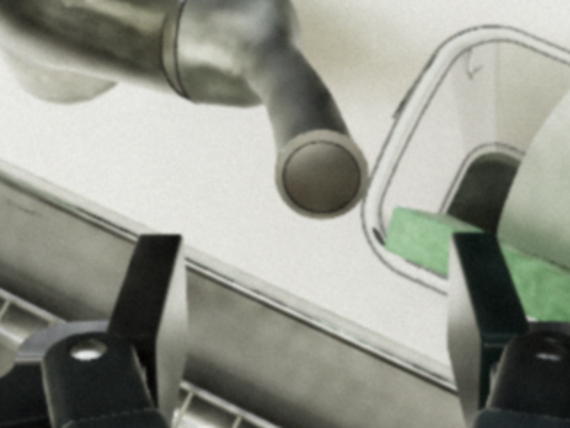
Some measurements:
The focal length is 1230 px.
How far does the point at (x=382, y=245) lie from the point of view of this shot? Reply in plain English.

Depth: 0.319m.

If you measured straight from the point at (x=86, y=66) to the point at (x=382, y=245) with a ruler, what would you get? Reply in plain English.

The distance is about 0.106m.

Which has the larger distance to the camera, the point at (x=313, y=167) or the point at (x=549, y=198)? Reply in plain English.

The point at (x=549, y=198).

Distance of the point at (x=128, y=249) from the lens? Reply in plain English.

The camera is 0.432m from the point at (x=128, y=249).

Quick one: depth of the point at (x=34, y=54)? Reply in plain English.

Roughly 0.372m.

How far is the point at (x=86, y=66) from me, looking through this camera? Reply in plain English.

That's 0.360m.

Any idea how far the point at (x=128, y=249) is from the point at (x=549, y=198)? Reply in plain English.

Close to 0.156m.

